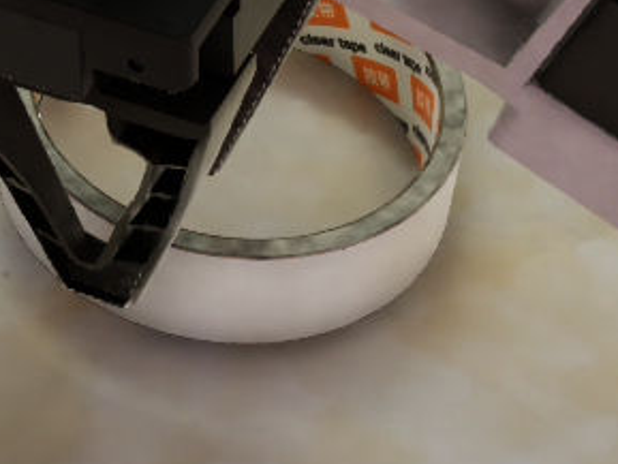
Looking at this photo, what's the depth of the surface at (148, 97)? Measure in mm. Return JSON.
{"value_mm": 689}
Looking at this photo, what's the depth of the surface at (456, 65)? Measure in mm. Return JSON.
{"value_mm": 683}
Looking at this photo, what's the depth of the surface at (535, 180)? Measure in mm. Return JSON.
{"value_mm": 828}
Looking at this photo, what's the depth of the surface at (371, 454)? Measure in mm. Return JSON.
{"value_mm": 774}
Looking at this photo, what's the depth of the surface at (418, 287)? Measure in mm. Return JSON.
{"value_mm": 804}
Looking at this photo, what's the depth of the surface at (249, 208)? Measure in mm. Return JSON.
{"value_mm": 813}
